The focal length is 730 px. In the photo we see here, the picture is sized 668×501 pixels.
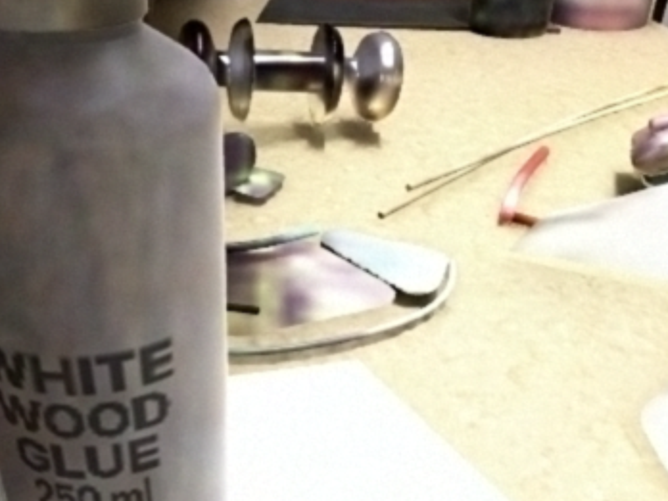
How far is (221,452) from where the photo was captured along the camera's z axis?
0.499 ft

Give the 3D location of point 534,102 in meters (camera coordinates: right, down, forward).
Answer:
(0.159, -0.115, 0.633)

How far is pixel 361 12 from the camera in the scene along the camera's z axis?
0.908 metres

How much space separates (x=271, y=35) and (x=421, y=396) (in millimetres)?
595

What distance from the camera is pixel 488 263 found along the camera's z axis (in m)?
0.390

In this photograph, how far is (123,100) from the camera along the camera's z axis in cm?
10.5

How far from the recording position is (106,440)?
0.412 feet

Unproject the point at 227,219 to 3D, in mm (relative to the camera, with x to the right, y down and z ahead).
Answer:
(-63, -15, 419)

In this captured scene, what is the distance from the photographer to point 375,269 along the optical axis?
36.2cm

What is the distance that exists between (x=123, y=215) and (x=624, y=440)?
230mm

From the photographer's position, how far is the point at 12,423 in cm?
12.6

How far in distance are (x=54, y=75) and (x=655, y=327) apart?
31.0 centimetres

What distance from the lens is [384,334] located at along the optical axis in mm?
327
